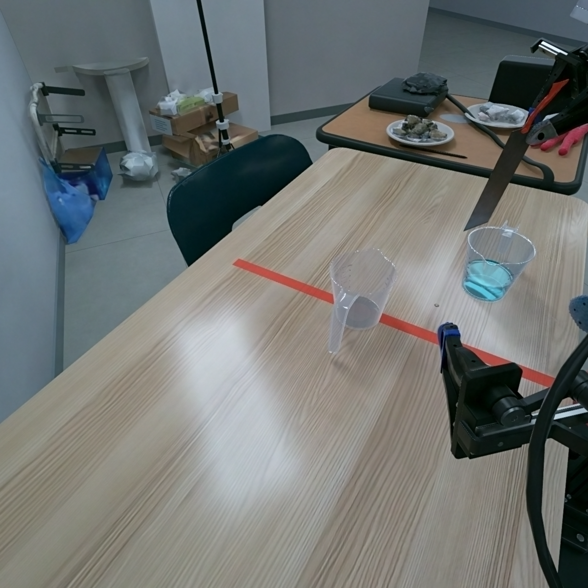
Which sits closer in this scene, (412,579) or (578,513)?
(412,579)

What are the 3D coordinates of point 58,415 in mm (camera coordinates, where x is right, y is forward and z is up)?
(-293, 494, -151)

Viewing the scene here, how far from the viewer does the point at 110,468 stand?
1.457 ft

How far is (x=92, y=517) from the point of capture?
0.408m

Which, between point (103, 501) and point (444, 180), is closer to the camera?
point (103, 501)

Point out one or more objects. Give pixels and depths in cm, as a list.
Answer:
- blue liquid container [489, 272]: 57.5 cm

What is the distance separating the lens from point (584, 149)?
1.003 metres

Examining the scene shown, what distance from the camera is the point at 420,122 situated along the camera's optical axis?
1.046m

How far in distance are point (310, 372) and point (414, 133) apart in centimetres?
78.4

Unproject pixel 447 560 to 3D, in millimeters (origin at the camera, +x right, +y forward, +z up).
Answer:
(145, 375, -252)

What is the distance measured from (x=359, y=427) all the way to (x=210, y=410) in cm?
18.4

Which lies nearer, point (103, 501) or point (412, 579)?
point (412, 579)

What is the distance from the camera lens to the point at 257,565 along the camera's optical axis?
37.5 cm

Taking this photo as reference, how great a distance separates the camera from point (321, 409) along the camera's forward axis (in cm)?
49.3

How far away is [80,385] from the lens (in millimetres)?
525

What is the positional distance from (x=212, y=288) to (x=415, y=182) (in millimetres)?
543

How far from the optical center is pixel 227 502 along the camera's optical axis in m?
0.416

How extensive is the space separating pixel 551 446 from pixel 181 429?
0.430 m
